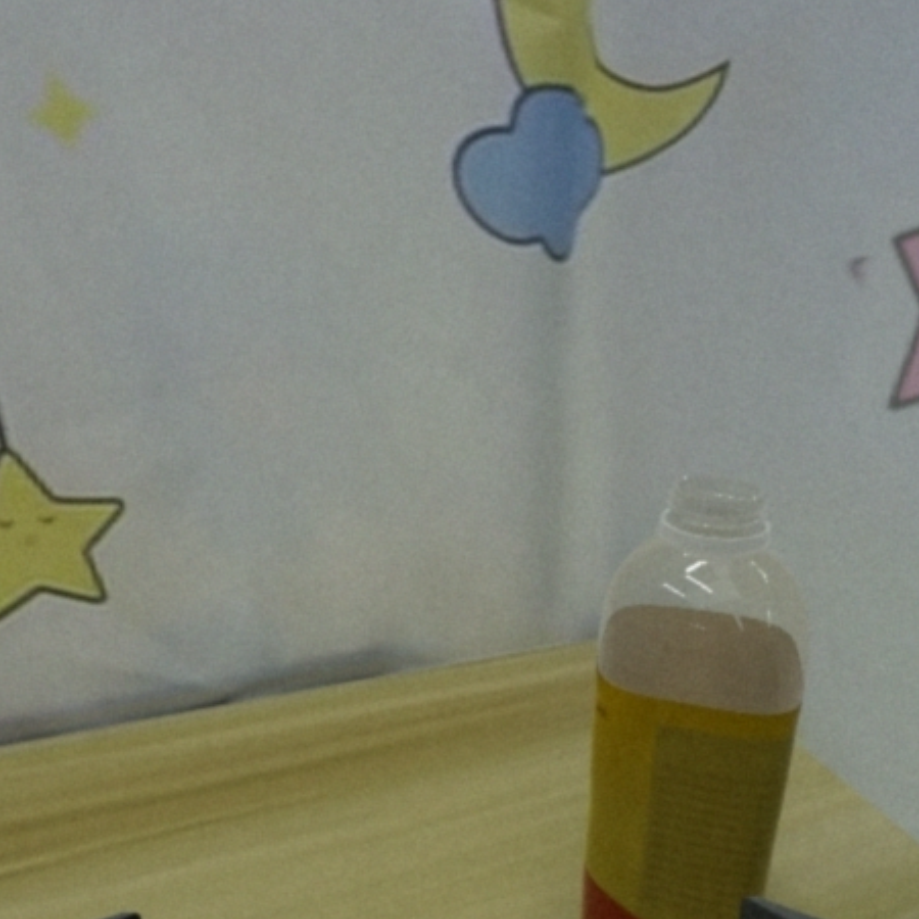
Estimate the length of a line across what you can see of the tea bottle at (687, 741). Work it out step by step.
Real size: about 5.3 cm
Edge pixels: (592, 728), (792, 757)
Size in pixels = sqrt((792 - 592)^2 + (757 - 728)^2) = 202 px
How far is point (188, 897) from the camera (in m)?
0.277
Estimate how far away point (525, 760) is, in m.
0.351
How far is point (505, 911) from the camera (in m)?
0.270
